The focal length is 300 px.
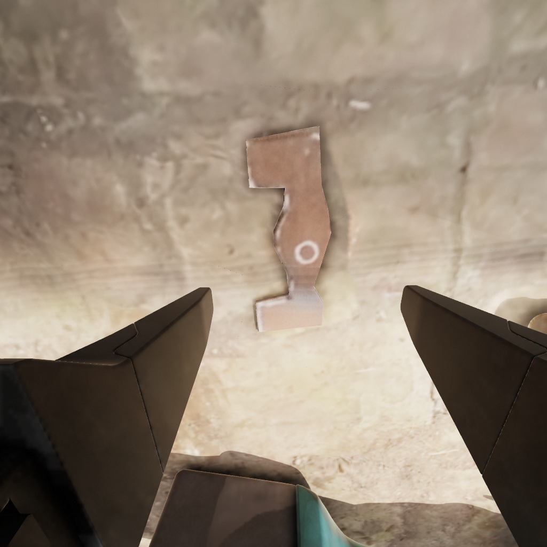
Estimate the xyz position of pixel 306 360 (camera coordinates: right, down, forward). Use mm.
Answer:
(22, 59, 201)

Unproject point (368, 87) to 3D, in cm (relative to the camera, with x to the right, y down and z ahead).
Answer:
(4.5, -8.8, 14.1)

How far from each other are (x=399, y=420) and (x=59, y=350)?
0.245 metres

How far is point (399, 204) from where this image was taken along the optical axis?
162 millimetres

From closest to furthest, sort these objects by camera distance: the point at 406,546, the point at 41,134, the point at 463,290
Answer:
the point at 41,134, the point at 463,290, the point at 406,546

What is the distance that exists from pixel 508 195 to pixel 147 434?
197mm

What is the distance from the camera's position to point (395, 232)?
0.553ft

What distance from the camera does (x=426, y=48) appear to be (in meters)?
0.134

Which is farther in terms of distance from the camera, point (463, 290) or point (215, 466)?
point (215, 466)

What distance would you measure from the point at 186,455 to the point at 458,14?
0.313m

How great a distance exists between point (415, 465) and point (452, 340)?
8.56 inches

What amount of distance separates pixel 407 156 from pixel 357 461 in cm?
22.7

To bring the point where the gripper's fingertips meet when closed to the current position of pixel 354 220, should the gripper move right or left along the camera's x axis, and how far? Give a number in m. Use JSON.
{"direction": "right", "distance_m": 0.033}

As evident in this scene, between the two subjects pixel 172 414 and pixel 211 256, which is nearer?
pixel 172 414

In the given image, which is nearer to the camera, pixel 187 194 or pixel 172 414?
pixel 172 414

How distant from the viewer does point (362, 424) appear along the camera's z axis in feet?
0.722

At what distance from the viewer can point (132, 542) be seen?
0.064 meters

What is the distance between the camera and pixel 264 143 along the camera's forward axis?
0.148 metres

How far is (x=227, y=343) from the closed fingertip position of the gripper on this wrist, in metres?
0.102

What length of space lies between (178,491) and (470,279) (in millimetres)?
246

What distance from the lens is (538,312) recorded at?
0.610 feet

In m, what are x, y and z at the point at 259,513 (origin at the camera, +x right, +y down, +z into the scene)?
(-0.010, 0.168, 0.208)

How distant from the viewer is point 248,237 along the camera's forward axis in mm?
171

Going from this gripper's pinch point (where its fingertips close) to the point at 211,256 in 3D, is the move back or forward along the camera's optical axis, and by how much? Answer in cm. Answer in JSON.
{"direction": "forward", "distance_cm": 6.4}

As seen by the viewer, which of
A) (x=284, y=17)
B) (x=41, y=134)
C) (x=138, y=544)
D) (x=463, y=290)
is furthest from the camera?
(x=463, y=290)

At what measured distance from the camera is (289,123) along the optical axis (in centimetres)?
14.8

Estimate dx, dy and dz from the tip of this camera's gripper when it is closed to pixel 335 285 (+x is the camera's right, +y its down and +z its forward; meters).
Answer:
(0.025, -0.003, 0.070)
